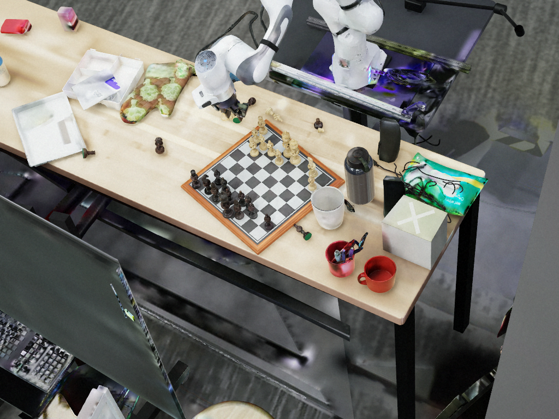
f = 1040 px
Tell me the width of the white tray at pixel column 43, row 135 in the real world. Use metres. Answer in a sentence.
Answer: In reality, the white tray at pixel column 43, row 135 is 0.19m wide.
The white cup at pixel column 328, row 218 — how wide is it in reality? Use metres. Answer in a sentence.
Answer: Width-wise, the white cup at pixel column 328, row 218 comes in at 0.10m.
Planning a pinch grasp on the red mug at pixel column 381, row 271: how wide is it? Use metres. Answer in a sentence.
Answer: Measured across, the red mug at pixel column 381, row 271 comes to 0.10m.
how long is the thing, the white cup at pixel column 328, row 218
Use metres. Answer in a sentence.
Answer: Measured end to end, the white cup at pixel column 328, row 218 is approximately 0.14m.
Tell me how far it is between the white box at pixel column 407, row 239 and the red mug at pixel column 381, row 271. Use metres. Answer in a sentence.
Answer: The actual distance between the white box at pixel column 407, row 239 and the red mug at pixel column 381, row 271 is close to 0.14m.
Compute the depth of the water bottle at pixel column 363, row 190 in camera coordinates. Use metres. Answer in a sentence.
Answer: The water bottle at pixel column 363, row 190 is at a depth of 3.20m.
